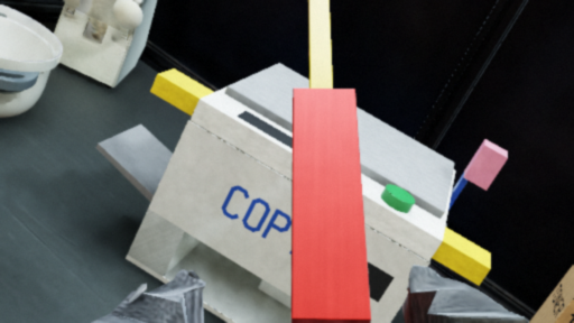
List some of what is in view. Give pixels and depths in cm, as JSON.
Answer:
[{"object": "red block", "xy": [316, 199], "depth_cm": 14.6}, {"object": "white rounded knob", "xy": [122, 10], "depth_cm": 63.4}]

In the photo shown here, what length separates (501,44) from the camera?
645mm

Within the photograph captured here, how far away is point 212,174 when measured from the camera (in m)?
0.43

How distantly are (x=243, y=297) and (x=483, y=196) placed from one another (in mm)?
297

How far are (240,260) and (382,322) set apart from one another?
0.10 meters

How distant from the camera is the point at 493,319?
10.8 cm

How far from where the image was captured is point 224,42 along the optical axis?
2.579 ft

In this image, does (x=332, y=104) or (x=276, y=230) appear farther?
(x=276, y=230)

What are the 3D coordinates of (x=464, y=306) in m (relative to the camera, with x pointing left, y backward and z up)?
(-0.030, -0.117, -0.025)

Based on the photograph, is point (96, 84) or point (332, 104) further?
point (96, 84)

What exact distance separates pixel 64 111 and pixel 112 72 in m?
0.09

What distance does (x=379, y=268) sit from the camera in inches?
16.42

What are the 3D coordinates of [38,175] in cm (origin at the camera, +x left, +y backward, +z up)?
(18.3, -50.9, -1.0)

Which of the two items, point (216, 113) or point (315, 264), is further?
point (216, 113)

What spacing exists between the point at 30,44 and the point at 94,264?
251 millimetres

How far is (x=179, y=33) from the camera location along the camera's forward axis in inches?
32.02

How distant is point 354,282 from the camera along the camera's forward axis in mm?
134

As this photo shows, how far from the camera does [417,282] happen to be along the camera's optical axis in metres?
0.13
